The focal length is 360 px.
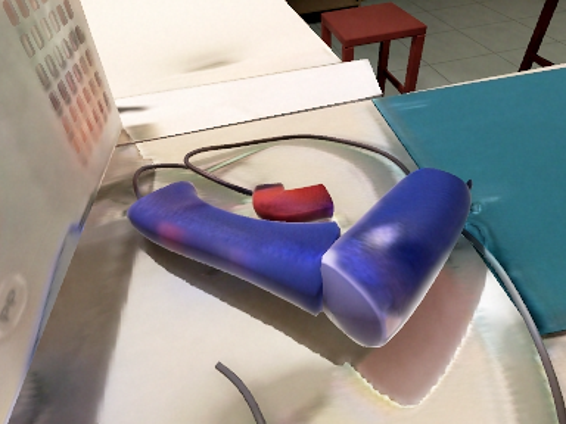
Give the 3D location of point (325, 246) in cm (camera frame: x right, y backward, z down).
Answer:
(1.9, -15.9, 1.6)

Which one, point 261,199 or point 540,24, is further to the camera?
point 540,24

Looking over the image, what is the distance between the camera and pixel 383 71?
5.047 ft

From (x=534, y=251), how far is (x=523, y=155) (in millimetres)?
86

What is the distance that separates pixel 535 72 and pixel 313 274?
311mm

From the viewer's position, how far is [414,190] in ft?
0.563

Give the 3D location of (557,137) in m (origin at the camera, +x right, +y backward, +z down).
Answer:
(0.196, -0.250, -0.053)

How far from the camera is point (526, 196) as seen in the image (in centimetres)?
21.4

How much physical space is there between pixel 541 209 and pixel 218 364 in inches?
7.80

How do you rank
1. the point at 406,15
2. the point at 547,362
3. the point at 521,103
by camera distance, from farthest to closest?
the point at 406,15, the point at 521,103, the point at 547,362

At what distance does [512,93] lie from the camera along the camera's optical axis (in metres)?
0.296

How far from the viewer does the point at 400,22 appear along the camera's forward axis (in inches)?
48.07

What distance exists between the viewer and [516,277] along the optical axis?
0.579 feet

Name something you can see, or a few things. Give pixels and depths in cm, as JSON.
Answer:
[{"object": "stool", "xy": [358, 22], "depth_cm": 125.4}]

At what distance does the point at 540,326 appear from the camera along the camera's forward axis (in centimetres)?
15.9

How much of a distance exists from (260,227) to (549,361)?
136mm

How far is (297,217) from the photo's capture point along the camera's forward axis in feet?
0.642

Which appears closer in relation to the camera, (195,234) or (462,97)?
(195,234)
